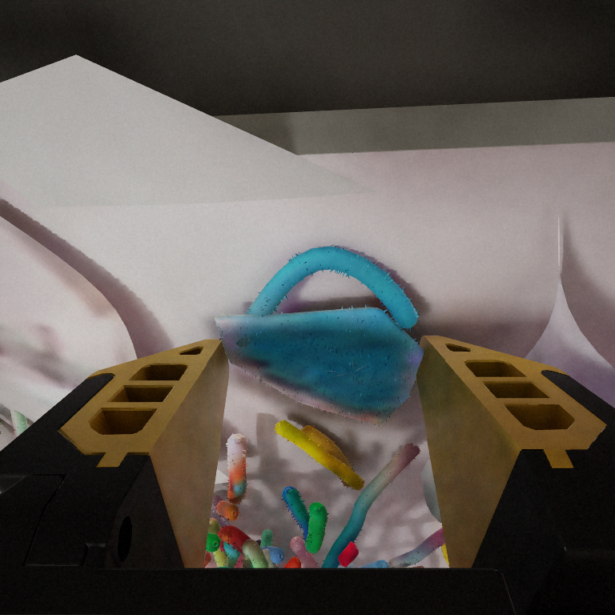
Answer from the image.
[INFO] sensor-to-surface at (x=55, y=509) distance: 68 mm.
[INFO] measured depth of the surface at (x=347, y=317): 125 mm.
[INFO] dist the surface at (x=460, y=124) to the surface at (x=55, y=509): 102 mm.
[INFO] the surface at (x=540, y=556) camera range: 75 mm.
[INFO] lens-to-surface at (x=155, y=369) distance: 120 mm.
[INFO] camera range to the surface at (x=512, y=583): 85 mm.
